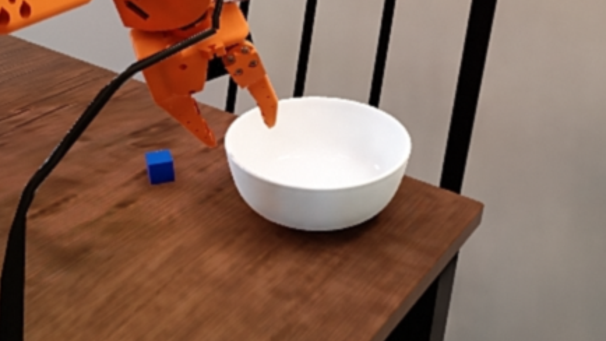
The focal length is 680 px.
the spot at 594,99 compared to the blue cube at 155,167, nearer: the blue cube at 155,167
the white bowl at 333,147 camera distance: 55.9cm
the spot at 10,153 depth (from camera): 57.8cm
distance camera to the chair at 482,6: 62.5cm
